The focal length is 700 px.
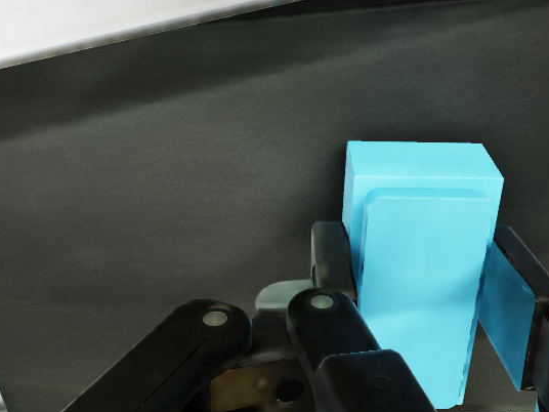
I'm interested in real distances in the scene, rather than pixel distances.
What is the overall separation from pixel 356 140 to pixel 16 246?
9.2 centimetres

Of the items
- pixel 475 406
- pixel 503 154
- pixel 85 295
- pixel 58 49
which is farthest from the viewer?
pixel 475 406

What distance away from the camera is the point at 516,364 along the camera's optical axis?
139 millimetres

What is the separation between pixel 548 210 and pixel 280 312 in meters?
0.086

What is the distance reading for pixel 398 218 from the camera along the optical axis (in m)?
0.146

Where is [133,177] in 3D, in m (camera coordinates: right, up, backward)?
(-0.035, 0.007, -0.173)

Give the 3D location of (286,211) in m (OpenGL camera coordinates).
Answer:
(0.003, -0.001, -0.177)

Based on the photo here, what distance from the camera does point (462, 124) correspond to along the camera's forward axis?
0.542 ft

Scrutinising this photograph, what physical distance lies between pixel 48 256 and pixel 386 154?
0.093 m

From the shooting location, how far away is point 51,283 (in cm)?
18.9

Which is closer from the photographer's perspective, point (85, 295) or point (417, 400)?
point (417, 400)

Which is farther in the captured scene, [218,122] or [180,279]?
[180,279]

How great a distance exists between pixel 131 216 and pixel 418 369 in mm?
81

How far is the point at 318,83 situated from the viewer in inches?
6.31

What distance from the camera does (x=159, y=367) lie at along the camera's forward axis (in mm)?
102

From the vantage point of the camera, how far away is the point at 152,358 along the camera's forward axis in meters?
0.104

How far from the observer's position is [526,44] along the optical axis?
0.510 ft

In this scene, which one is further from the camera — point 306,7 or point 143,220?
point 143,220

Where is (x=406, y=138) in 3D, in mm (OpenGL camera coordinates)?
(32, 16, -167)

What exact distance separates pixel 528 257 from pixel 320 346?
0.197ft

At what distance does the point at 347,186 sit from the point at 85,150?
0.209 feet

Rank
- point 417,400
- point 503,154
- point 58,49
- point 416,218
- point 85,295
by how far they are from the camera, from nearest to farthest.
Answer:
point 417,400 < point 58,49 < point 416,218 < point 503,154 < point 85,295

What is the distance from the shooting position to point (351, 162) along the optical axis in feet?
0.503
